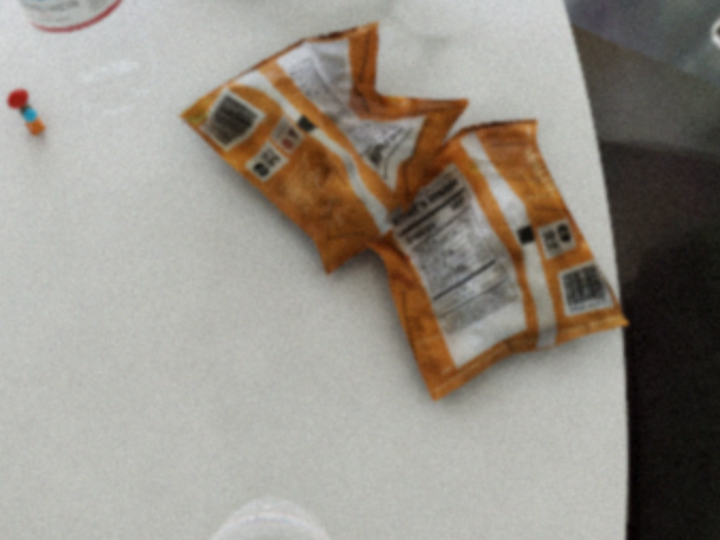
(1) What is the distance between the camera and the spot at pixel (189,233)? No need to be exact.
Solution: Its depth is about 37 cm.
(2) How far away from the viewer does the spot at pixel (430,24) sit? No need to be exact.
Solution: 44 cm, roughly.
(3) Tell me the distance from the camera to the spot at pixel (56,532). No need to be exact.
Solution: The spot at pixel (56,532) sits about 30 cm away.
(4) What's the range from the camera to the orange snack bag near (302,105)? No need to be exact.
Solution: Depth: 33 cm.
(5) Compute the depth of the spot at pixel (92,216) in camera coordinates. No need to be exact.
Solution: It's about 36 cm away.
